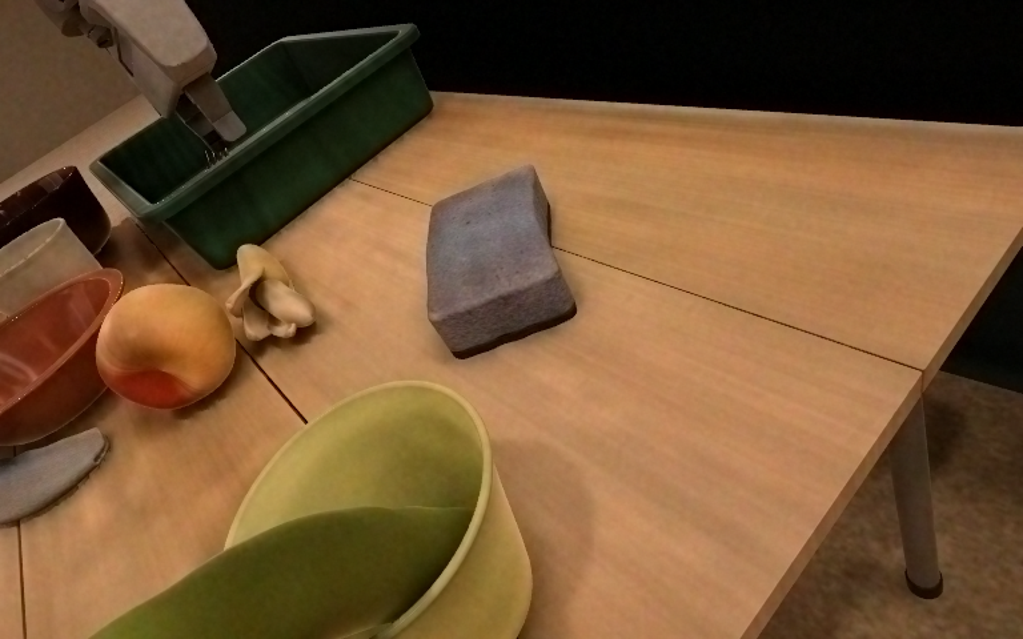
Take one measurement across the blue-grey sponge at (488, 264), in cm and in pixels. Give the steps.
True size ≈ 6.4 cm
Edges: (427, 287), (551, 241)
Size in the image = √((551 − 427)² + (287 − 241)²) = 132 px
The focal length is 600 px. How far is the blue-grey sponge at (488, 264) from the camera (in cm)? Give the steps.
Distance = focal length × true size ÷ size in the image = 600 × 6.4 ÷ 132 = 29.1 cm
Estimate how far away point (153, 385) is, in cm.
33.0
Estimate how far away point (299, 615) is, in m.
0.095
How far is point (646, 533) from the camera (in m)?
0.194
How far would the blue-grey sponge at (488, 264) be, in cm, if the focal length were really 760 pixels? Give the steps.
Distance = focal length × true size ÷ size in the image = 760 × 6.4 ÷ 132 = 36.8 cm
